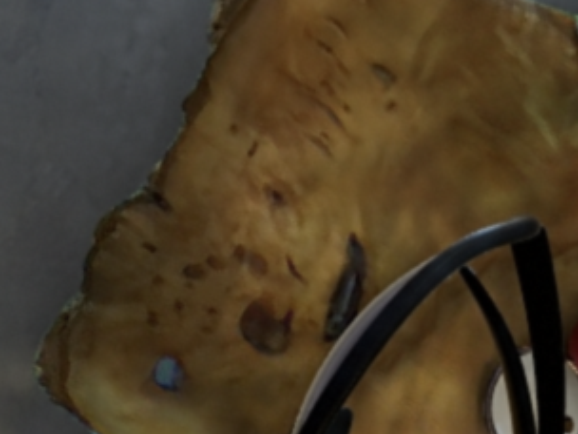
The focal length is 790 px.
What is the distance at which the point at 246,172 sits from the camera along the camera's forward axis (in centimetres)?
17.3

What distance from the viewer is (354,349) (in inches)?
5.86

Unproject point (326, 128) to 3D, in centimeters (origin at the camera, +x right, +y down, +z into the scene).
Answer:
(0.8, -2.0, 18.2)

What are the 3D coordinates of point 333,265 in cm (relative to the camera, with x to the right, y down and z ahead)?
(1.0, 1.1, 18.7)

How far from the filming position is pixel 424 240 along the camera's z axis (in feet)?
0.644

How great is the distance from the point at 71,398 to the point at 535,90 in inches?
4.66

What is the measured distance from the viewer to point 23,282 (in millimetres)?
217

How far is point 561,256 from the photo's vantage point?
0.205m

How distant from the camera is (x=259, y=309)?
0.178 meters

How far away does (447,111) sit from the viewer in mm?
187

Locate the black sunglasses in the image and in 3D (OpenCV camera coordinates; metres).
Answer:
(529, 242), at (0.051, 0.005, 0.169)

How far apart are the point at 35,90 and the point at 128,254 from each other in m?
0.079

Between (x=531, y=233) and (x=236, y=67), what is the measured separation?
0.069 meters

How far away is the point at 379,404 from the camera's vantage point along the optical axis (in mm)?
199

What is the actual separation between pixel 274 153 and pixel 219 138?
1.5 centimetres
